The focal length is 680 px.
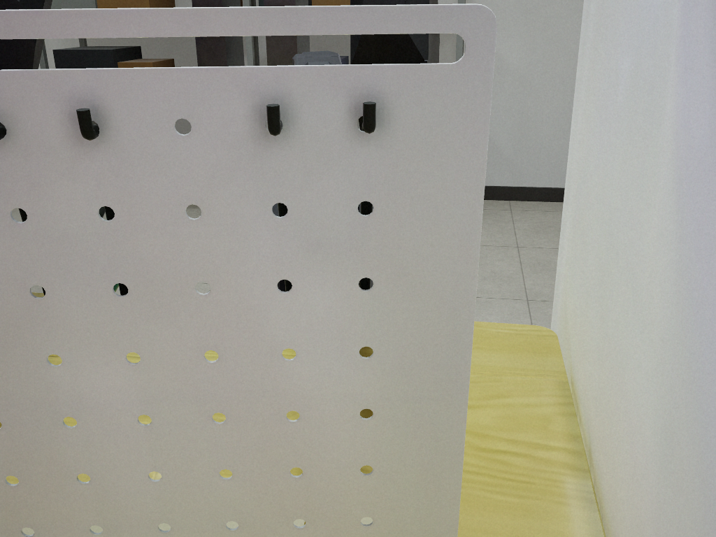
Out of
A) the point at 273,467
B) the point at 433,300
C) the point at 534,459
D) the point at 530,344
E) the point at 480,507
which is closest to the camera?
the point at 433,300

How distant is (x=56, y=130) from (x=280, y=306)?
8.4cm

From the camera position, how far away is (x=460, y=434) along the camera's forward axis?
244 millimetres

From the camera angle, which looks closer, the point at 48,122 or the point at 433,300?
the point at 48,122

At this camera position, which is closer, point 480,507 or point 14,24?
point 14,24

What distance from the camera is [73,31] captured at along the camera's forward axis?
7.07 inches

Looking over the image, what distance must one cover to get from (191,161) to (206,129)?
1.1cm

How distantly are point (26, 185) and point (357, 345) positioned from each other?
113mm

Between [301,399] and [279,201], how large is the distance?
7.3 centimetres

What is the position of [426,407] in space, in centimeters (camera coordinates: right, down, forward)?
(2.4, 4.9, 23.8)

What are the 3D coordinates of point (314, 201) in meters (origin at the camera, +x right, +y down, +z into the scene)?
(-0.013, -0.020, 0.203)

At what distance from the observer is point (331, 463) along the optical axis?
248 millimetres

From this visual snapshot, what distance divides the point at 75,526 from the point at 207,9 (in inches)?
7.75

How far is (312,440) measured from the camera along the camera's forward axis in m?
0.24

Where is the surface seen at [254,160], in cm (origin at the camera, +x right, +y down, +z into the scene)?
(-3.0, -3.1, 19.7)

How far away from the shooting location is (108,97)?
18.7cm

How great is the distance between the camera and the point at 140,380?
0.23m

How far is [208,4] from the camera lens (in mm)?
854

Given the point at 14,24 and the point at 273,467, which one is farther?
the point at 273,467

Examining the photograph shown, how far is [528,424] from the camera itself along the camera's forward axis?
1.526 ft

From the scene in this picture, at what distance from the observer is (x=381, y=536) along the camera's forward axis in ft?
0.87

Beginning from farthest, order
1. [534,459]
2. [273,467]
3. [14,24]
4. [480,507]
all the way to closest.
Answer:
[534,459]
[480,507]
[273,467]
[14,24]

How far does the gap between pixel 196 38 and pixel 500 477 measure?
2.262 ft
